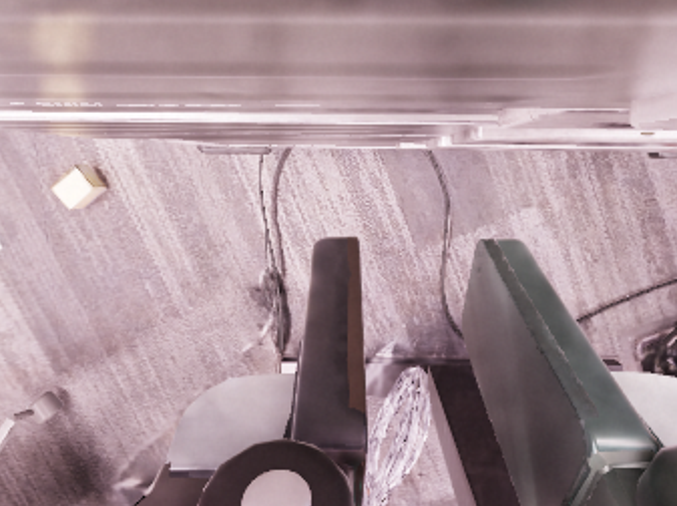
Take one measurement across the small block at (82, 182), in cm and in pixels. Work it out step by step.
Actual span ≈ 7.2 cm
Opposite edges: (62, 200), (94, 172)
Span in pixels = √((94 - 62)² + (200 - 172)²) = 43 px
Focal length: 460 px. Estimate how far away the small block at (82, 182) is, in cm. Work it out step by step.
Depth = focal length × actual span / span in pixels = 460 × 7.2 / 43 = 77.0 cm
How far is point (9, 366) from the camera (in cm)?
91.5
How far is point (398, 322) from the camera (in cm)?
88.0
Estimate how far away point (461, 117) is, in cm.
16.6
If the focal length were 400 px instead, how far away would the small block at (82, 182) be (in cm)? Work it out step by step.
Depth = focal length × actual span / span in pixels = 400 × 7.2 / 43 = 67.0 cm
